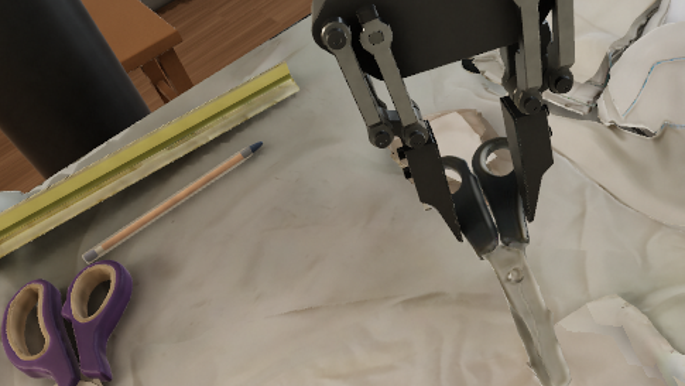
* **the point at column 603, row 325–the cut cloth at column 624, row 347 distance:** 1.5 cm
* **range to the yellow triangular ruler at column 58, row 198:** 42.8 cm
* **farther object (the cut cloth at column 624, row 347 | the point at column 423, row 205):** the point at column 423, row 205
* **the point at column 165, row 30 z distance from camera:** 119.8 cm
